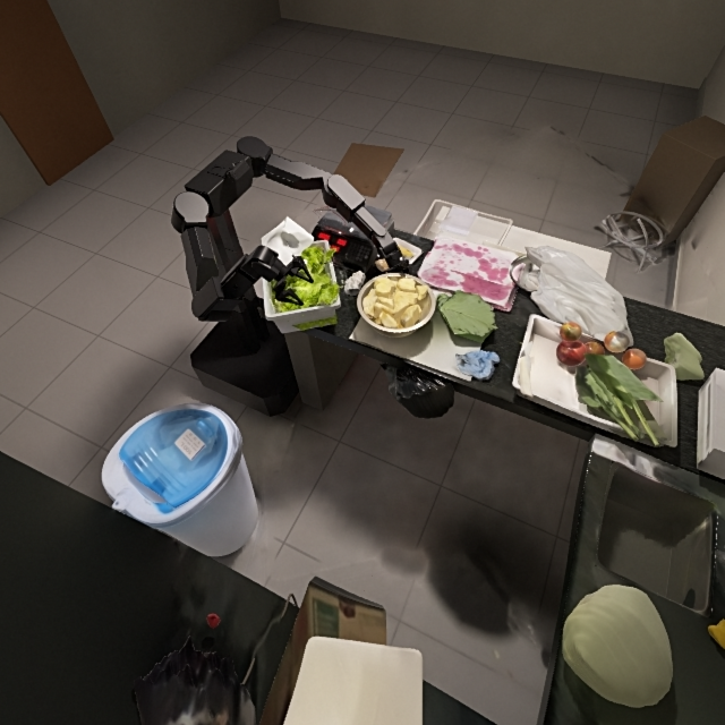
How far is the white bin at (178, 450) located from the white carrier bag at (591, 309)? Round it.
5 ft
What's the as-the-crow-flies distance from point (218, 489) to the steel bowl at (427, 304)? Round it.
3 ft
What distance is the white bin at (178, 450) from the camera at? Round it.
6 ft
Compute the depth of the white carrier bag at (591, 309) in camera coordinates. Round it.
6 ft
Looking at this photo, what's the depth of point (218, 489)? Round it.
6 ft
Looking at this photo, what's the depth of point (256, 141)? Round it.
6 ft
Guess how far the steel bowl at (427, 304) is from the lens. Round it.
6 ft
